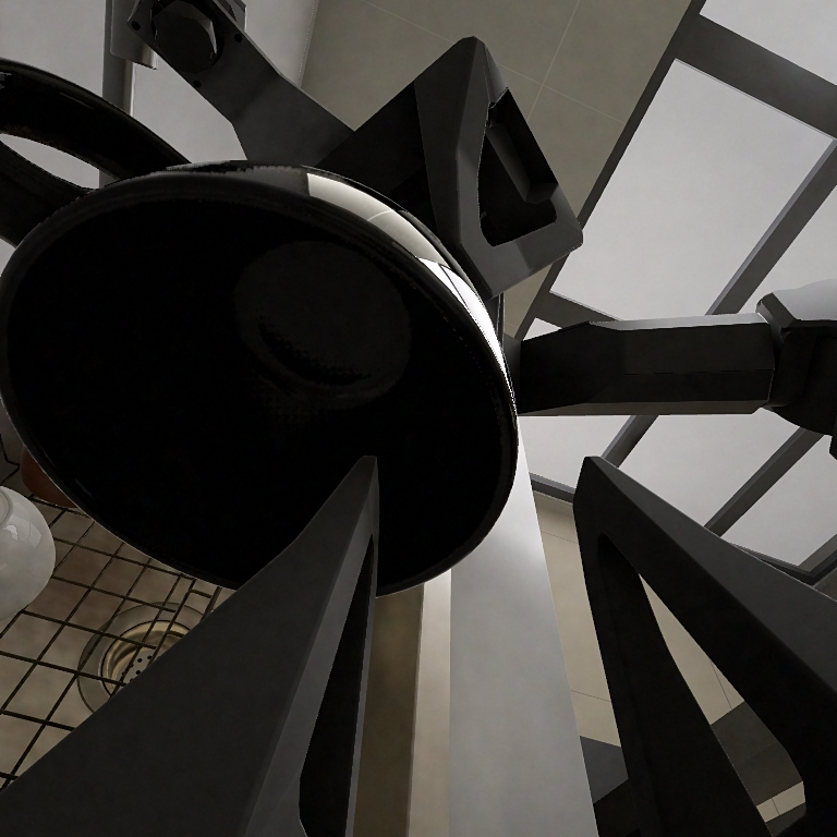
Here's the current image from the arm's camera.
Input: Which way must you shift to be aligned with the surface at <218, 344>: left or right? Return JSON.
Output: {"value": "left"}
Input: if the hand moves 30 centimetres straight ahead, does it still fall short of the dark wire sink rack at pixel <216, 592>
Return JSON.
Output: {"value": false}
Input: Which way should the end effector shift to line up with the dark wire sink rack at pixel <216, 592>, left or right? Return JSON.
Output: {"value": "left"}
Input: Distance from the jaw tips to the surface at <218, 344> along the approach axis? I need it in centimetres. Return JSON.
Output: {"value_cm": 6.0}
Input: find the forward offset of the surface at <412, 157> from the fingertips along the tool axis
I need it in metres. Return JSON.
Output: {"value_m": 0.101}
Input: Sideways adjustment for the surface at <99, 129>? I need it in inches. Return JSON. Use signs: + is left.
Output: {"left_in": 3.2}
